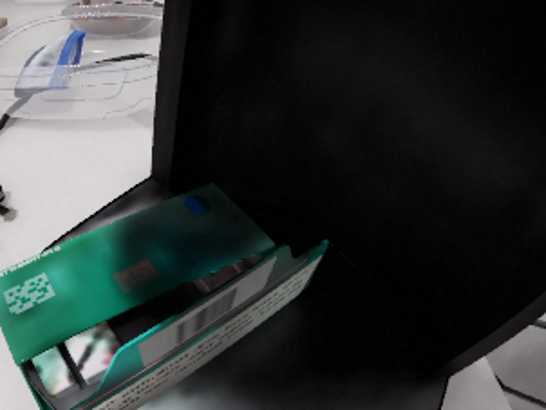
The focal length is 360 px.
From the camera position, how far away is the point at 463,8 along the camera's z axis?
0.278 feet

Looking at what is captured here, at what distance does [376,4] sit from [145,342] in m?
0.110

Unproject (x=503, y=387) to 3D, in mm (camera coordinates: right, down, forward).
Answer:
(144, 100, 164)

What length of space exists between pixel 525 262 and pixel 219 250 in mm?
99

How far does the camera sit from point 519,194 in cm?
9.4

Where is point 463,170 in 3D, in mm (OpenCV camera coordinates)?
(64, -13, 107)

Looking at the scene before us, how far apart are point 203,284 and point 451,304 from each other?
0.091 meters

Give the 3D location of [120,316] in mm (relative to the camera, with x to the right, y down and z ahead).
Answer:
(-44, 33, 94)

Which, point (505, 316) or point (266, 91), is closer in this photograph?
point (505, 316)

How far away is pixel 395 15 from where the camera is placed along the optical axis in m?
0.096

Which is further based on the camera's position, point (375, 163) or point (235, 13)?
point (375, 163)

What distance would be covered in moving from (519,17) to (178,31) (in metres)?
0.100

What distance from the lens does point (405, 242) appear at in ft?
0.436

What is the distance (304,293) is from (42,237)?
0.131m

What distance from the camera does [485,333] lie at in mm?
97

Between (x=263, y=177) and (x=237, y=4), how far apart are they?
7.3 centimetres

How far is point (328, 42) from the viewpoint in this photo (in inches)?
4.31

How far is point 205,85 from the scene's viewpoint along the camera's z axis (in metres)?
0.121

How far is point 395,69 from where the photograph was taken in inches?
4.17

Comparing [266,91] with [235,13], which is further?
[266,91]

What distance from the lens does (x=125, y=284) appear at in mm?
93
